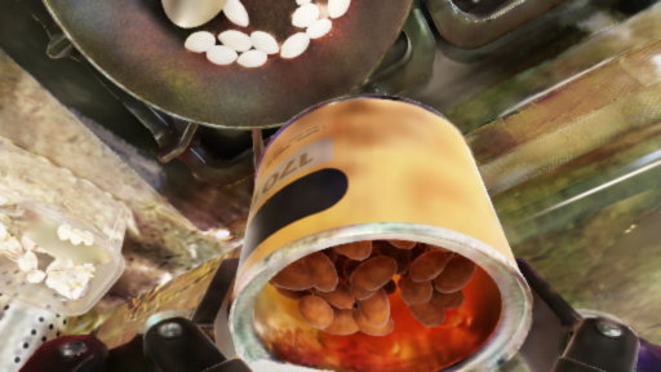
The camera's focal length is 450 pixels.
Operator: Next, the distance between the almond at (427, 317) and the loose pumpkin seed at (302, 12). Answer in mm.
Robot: Approx. 200mm.
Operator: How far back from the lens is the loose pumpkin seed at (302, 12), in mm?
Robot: Approx. 274mm.
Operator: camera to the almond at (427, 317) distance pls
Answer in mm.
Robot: Approx. 151mm.
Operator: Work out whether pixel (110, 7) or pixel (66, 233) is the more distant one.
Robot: Pixel (66, 233).
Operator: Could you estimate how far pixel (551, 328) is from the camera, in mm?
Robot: Approx. 111mm.
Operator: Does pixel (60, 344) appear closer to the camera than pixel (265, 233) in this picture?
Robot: Yes.
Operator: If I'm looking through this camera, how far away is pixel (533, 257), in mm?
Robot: Approx. 255mm.
